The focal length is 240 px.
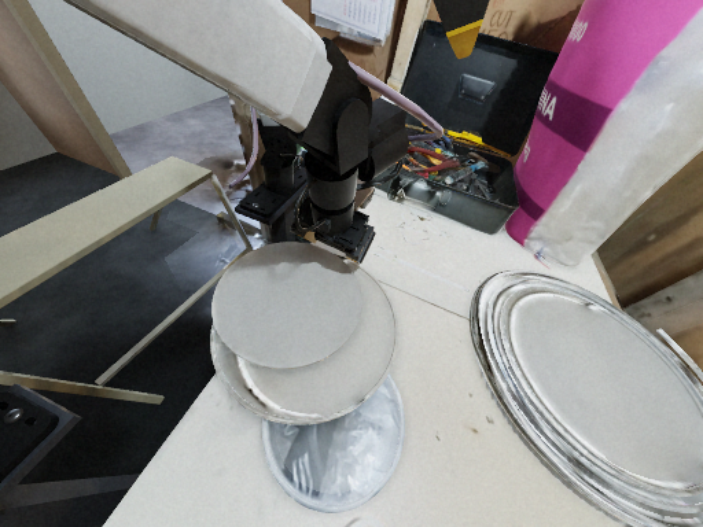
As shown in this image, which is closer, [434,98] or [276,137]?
[276,137]

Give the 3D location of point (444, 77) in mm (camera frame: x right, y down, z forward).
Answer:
(257, -516, 654)

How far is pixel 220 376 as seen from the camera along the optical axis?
270mm

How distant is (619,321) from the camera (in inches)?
16.35

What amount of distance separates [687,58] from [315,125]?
47.9 cm

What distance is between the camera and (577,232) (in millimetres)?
474

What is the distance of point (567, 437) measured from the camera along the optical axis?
27.8cm

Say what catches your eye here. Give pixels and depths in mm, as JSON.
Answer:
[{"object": "round silver-grey disc", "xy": [651, 450], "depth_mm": 287}, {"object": "light grey disc", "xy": [265, 323], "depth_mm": 312}, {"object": "wooden bench", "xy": [41, 240], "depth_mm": 730}]

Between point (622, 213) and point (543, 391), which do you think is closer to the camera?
point (543, 391)

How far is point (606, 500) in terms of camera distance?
255 millimetres

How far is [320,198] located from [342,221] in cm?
5.2

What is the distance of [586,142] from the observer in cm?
38.5

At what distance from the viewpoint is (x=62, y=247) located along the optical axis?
2.382ft

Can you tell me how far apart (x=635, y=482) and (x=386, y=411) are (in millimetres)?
274

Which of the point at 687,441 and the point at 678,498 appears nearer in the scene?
the point at 678,498

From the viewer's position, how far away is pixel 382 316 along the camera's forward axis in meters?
0.37

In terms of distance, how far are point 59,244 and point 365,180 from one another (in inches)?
40.24

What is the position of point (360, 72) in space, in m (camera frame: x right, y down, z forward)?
(0.006, -0.136, 0.167)
